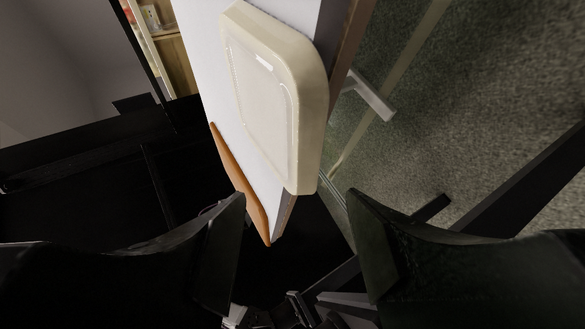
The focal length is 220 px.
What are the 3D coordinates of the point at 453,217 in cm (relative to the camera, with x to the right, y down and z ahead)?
(62.1, 20.6, 84.9)

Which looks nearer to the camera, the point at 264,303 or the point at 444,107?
the point at 444,107

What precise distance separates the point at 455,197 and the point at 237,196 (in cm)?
93.3

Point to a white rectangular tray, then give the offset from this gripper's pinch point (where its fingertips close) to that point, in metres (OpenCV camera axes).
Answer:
(273, 115), offset (-0.016, -0.054, 0.034)

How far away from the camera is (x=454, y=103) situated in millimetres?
685

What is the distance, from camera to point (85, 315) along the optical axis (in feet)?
0.13

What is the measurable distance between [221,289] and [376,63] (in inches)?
37.96

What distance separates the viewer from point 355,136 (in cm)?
115.5

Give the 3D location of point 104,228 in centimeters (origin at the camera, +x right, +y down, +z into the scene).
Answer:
(-118.7, 40.2, 139.0)

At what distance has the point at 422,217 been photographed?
0.78 m

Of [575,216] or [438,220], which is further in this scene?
[438,220]

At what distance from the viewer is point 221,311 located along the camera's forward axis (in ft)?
0.33

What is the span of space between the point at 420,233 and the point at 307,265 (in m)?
1.66

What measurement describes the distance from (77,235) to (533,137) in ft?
6.98

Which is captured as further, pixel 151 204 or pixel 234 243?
pixel 151 204

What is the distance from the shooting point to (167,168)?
66.23 inches

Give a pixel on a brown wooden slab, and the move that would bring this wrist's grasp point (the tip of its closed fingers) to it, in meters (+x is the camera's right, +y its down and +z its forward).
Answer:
[232, 166], offset (-0.164, -0.010, 0.455)

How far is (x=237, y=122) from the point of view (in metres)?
0.39

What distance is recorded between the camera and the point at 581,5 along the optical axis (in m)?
0.42
